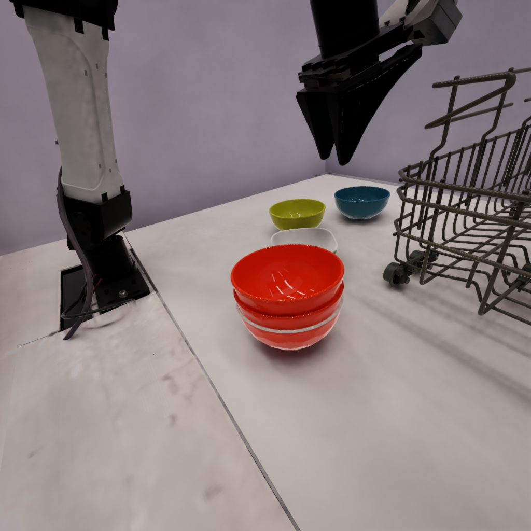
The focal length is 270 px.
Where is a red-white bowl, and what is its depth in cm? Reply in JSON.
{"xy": [290, 343], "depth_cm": 25.7}
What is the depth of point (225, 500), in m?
0.19
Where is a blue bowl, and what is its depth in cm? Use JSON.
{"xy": [361, 196], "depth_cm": 63.8}
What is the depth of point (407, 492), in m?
0.19
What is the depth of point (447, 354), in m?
0.28
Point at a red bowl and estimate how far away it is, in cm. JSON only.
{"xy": [291, 323], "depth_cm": 24.0}
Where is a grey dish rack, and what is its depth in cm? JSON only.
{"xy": [392, 275], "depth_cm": 36.3}
